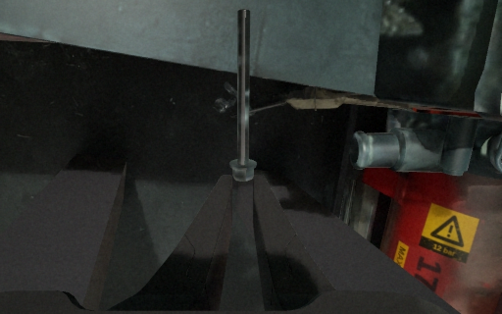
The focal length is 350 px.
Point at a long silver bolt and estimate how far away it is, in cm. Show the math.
Location: (239, 166)
Edges: (243, 9), (243, 181)
Size in the image = 181 - 9 = 172 px
Real size ≈ 6.0 cm
Distance = focal length * real size / size in the image = 350 * 6.0 / 172 = 12.2 cm
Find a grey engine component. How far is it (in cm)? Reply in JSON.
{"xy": [433, 146], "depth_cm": 21.9}
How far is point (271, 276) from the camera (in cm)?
9.4
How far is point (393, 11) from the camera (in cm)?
22.4
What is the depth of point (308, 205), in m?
0.878
